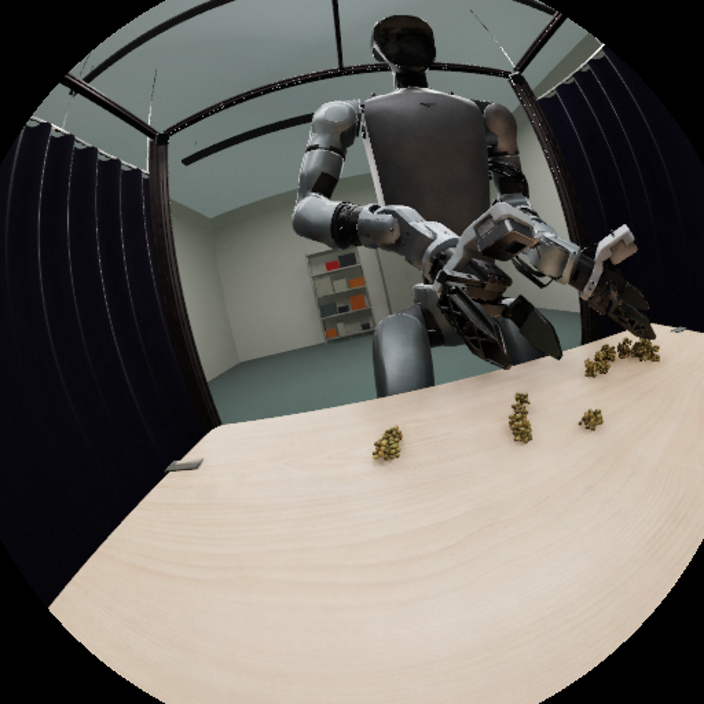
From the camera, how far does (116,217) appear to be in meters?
1.01

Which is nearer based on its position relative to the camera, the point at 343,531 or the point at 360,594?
the point at 360,594

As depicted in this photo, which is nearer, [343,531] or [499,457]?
[343,531]

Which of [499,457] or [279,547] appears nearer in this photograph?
[279,547]

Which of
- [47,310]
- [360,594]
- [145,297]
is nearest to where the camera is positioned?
[360,594]

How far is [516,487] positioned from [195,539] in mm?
211

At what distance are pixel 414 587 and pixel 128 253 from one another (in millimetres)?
1870

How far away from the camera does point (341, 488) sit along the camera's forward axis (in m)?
0.18

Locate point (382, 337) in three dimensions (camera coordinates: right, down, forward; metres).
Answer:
(0.049, -0.023, 0.429)

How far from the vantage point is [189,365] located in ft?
3.68

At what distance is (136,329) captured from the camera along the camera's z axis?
3.852ft

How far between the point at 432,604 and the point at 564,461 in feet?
0.41

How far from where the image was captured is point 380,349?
1.388 feet

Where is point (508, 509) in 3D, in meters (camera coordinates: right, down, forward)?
(0.087, 0.088, 0.118)

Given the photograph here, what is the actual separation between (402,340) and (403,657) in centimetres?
39.2

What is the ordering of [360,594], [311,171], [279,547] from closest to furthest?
[360,594] → [279,547] → [311,171]

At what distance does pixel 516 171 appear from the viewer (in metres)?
0.34

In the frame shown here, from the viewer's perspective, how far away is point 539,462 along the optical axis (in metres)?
0.14

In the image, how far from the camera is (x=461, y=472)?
16.5 cm

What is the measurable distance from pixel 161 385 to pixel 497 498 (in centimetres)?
166.1

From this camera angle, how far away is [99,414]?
0.79 metres

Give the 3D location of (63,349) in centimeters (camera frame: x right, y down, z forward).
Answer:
(-117.0, -0.8, 67.2)

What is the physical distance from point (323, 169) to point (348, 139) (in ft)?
0.29
